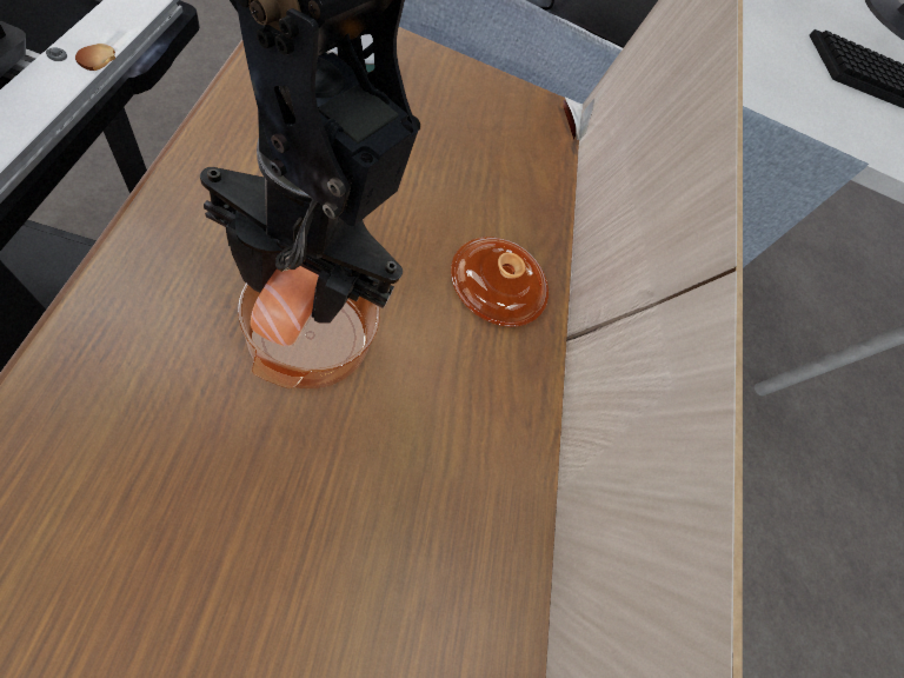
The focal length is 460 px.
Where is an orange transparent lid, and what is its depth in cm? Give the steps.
Pixel: (479, 274)
Opposite edges: (462, 245), (536, 318)
Apparent span = √((536 - 462)² + (318 - 245)²) = 104 px
Physical span ≈ 8.7 cm
Distance from the camera = focal length × physical span / apparent span = 460 × 8.7 / 104 = 38.5 cm
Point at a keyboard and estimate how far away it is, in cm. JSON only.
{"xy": [842, 54], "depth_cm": 78.8}
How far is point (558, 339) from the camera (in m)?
0.385
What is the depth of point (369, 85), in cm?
15.2
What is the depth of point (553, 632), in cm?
27.9
